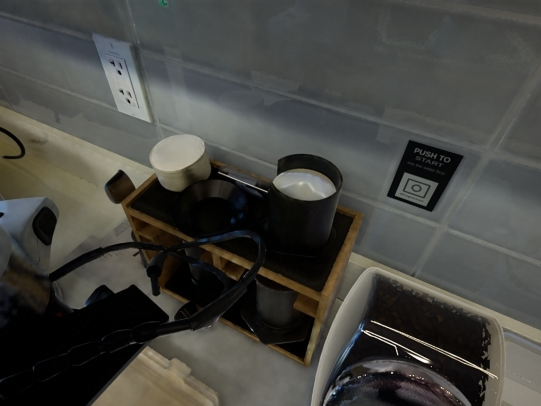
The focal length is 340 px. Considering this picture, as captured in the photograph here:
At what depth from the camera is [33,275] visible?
215 millimetres

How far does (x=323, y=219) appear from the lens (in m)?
0.31

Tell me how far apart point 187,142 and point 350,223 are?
210 mm

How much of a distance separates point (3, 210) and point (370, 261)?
39.8 centimetres

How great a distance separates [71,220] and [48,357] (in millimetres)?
494

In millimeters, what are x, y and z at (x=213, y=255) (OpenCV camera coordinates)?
(-62, 57, 363)

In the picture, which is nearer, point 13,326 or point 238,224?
point 13,326

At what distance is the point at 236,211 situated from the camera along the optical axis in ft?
1.20

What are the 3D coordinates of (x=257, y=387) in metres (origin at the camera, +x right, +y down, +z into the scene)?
(-0.018, 0.240, 0.437)

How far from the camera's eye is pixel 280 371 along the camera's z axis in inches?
17.76

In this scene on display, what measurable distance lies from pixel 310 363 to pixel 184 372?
0.17 meters

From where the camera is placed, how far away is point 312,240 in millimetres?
324

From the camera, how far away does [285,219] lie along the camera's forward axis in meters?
0.31

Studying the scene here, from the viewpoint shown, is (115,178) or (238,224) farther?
(115,178)

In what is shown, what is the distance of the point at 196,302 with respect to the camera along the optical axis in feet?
1.64

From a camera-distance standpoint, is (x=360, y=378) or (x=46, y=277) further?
(x=360, y=378)

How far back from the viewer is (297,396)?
1.413 ft
